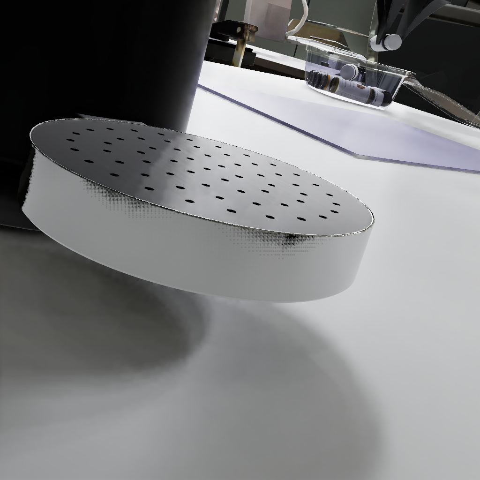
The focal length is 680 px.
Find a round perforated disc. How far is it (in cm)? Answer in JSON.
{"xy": [105, 240], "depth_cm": 13.7}
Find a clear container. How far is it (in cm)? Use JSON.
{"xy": [361, 73], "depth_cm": 97.2}
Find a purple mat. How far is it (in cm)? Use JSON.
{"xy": [356, 134], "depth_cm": 62.0}
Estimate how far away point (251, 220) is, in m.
0.140
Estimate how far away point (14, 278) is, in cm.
16.9
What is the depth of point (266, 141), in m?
0.470
